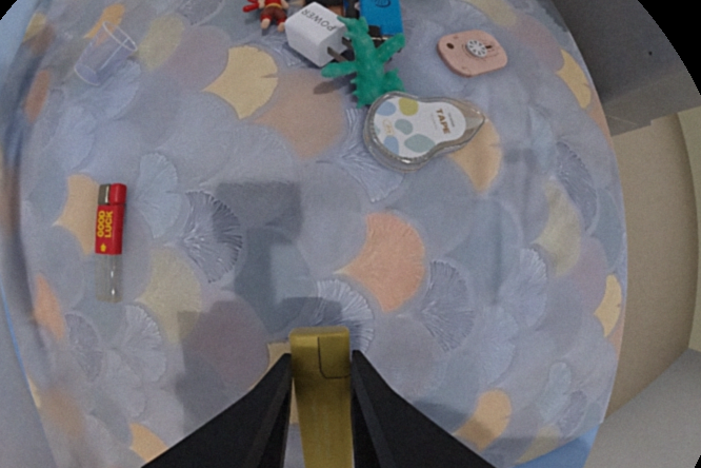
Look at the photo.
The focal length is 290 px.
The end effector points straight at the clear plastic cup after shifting 15.1 cm left and 17.1 cm up.
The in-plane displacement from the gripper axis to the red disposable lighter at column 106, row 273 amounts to 14.1 cm left and 1.6 cm up.
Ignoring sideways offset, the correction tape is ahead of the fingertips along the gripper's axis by 6.7 cm.
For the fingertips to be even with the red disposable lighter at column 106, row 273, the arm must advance 4.8 cm.
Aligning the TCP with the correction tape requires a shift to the right.
